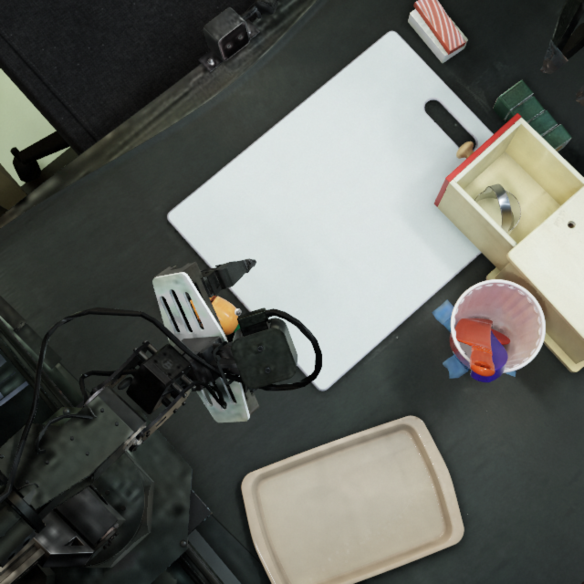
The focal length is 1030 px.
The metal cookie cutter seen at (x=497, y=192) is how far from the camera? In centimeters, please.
About 114.5 centimetres.
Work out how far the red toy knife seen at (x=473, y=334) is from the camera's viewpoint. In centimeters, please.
About 111.9 centimetres.
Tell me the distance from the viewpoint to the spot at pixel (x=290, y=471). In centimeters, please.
About 115.5 centimetres.
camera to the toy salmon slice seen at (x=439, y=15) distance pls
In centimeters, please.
About 124.4 centimetres.
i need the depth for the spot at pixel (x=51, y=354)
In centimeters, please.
About 117.8 centimetres.
